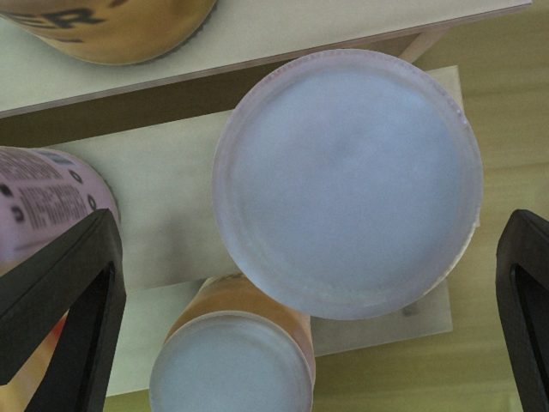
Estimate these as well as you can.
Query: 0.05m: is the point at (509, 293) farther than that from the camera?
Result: yes
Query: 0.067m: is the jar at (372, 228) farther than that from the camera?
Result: yes
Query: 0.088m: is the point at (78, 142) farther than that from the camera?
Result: yes
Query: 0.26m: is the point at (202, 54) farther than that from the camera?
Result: no
